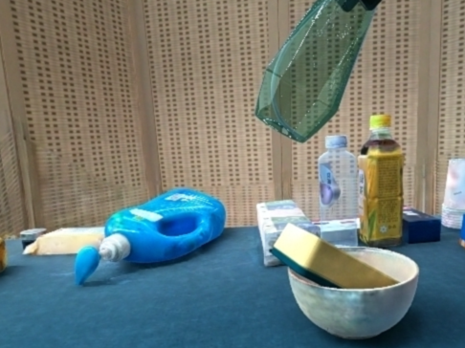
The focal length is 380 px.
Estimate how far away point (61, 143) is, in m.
1.102
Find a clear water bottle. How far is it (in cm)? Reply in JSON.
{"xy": [336, 190], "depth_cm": 55.1}
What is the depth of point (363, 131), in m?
1.269
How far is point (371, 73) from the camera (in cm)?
123.9
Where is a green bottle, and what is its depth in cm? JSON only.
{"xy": [318, 61], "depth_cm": 41.0}
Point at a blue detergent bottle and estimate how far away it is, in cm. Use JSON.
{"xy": [170, 232], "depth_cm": 60.8}
